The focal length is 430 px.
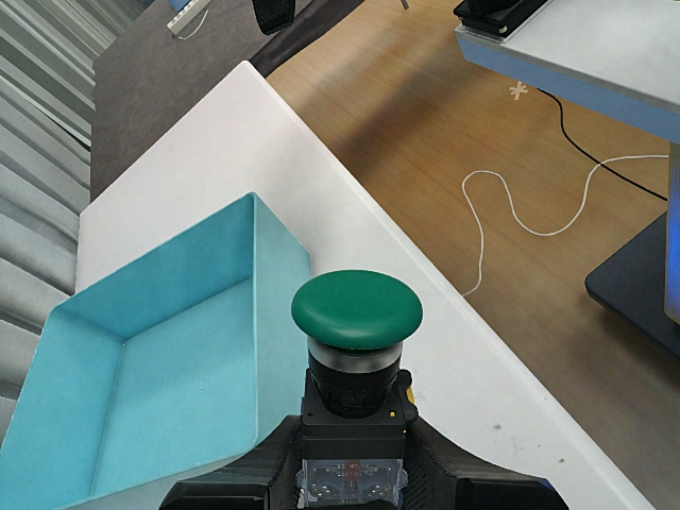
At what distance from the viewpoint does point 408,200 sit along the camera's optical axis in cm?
146.0

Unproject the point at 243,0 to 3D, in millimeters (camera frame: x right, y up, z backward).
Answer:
(-247, 654, -1104)

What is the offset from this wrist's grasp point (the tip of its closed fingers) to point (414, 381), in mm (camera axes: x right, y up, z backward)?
(54, -30, -174)

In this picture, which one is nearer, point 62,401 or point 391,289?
point 391,289

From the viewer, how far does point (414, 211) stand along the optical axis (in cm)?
141.8

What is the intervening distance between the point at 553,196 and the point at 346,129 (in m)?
0.96

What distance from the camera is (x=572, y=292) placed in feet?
3.37

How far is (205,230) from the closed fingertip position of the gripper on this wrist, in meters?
0.32

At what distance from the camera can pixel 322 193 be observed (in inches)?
20.08

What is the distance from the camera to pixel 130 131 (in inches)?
41.62

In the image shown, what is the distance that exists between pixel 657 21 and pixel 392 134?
135.5 centimetres

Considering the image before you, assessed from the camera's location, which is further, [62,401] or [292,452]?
[62,401]

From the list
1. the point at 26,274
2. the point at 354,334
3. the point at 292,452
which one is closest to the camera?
the point at 354,334

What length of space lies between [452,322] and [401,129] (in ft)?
4.74

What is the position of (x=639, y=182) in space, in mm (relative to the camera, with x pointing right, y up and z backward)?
(749, 182, -1075)

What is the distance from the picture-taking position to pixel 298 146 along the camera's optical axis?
592 mm

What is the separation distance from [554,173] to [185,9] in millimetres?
1177

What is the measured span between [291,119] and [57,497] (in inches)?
21.03

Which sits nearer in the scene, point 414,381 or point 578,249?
point 414,381

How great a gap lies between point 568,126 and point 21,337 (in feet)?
4.55

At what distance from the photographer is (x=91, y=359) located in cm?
52.1

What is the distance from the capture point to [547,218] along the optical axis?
1.16m

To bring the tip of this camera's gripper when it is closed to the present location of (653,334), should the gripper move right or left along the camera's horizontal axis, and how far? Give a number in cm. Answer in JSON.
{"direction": "right", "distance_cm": 59.1}

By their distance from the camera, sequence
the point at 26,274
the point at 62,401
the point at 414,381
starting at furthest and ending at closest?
the point at 26,274, the point at 62,401, the point at 414,381

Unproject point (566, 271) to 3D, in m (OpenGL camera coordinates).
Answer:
(0.559, -0.041, -1.059)

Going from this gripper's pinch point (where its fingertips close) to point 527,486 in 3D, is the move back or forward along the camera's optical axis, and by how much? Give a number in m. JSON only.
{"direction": "back", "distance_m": 0.071}

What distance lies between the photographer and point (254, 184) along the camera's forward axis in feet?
1.98
